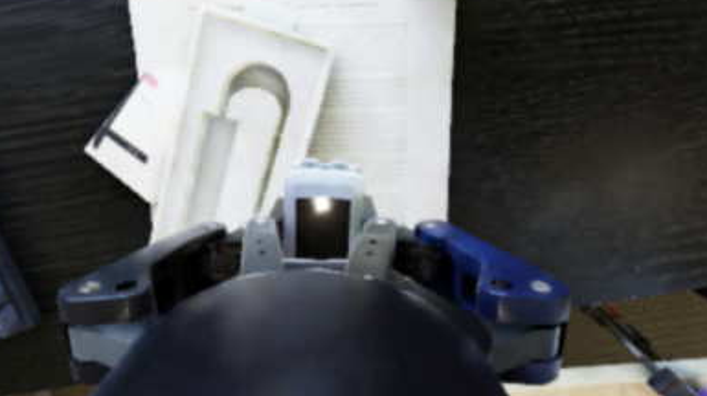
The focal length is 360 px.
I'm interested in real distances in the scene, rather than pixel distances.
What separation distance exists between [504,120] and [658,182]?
13.4cm

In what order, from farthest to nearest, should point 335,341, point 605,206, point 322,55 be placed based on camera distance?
point 605,206
point 322,55
point 335,341

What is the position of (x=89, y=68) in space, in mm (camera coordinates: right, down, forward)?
(-193, -95, 247)

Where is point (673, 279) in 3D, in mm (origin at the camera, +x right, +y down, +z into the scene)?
(263, 65, 322)

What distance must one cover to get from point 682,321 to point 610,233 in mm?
1287

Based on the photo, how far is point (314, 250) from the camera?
165 millimetres

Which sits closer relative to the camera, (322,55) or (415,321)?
(415,321)

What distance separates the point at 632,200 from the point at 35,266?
1.580 feet

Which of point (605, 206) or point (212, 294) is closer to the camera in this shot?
point (212, 294)

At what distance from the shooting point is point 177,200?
0.831 feet

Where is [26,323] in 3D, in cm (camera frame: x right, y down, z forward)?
(-26.2, 9.9, 28.5)

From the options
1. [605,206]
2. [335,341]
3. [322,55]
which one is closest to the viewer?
[335,341]

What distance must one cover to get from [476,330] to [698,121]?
12.54 inches

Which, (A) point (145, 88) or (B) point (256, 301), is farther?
(A) point (145, 88)

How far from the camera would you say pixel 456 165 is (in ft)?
0.932

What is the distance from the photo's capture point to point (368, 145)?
27.3 centimetres

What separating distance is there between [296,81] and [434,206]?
142 millimetres

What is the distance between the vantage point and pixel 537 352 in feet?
0.334

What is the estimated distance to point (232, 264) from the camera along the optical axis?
14.0 centimetres

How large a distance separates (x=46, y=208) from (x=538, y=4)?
40.0 cm

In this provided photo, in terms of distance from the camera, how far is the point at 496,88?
26.9cm

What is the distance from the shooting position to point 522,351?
9.9 cm

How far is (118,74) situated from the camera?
24.9 centimetres
